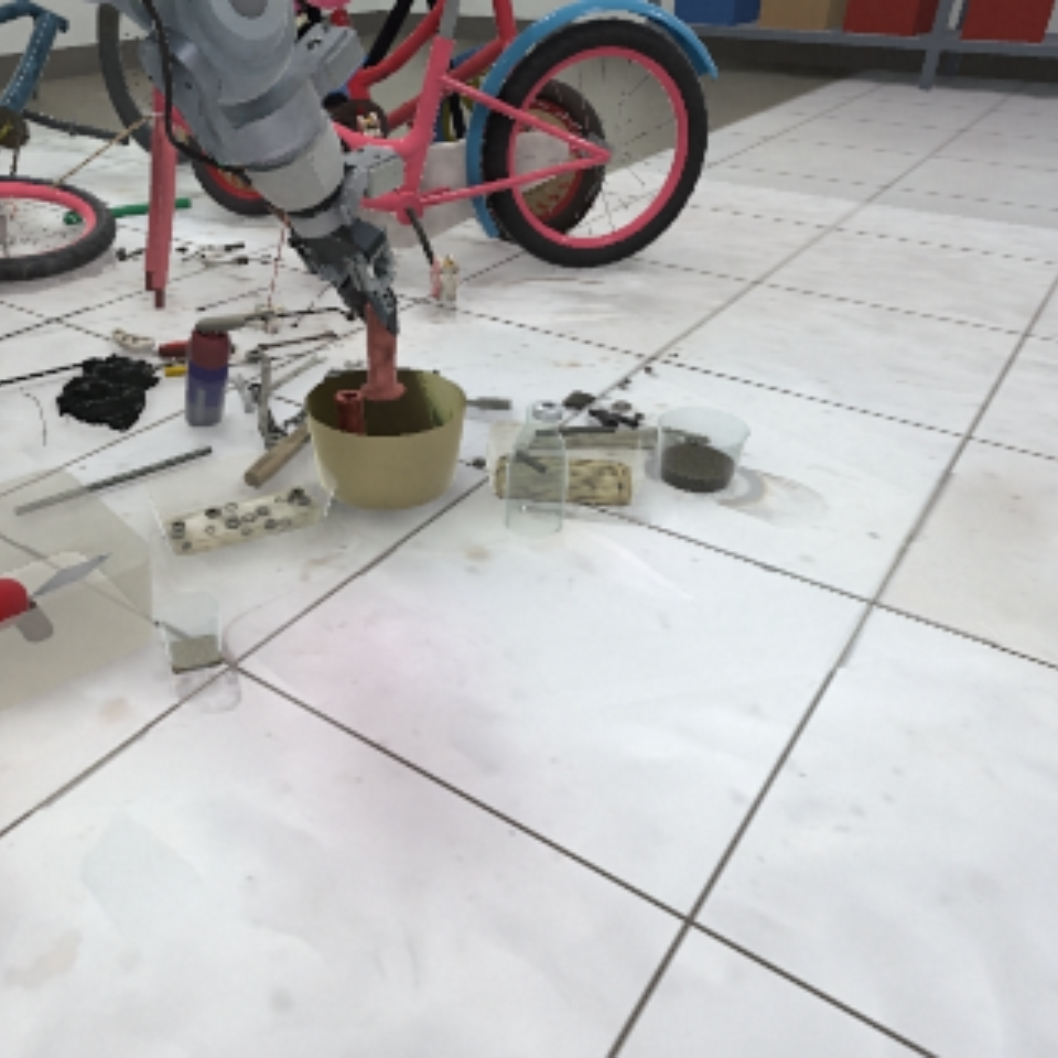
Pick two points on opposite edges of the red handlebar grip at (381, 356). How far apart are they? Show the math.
Actual size ≈ 7.3 cm
Opposite edges: (381, 324), (381, 400)
Size in pixels = 400 − 324 = 76 px
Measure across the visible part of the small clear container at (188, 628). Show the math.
Actual size ≈ 6.4 cm
Opposite edges: (185, 592), (193, 670)
Size in pixels = √((193 − 185)² + (670 − 592)²) = 78 px
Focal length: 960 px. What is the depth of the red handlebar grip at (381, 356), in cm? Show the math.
Depth = focal length × actual size / size in pixels = 960 × 7.3 / 76 = 92.2 cm
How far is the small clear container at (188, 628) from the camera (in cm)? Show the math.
Depth = focal length × actual size / size in pixels = 960 × 6.4 / 78 = 78.8 cm
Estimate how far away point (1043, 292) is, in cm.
149.0
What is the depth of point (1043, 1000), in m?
0.526
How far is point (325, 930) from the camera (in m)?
0.565
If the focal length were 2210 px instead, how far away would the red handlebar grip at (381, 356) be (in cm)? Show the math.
Depth = focal length × actual size / size in pixels = 2210 × 7.3 / 76 = 212.3 cm
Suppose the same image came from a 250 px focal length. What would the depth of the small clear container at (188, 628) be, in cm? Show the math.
Depth = focal length × actual size / size in pixels = 250 × 6.4 / 78 = 20.5 cm
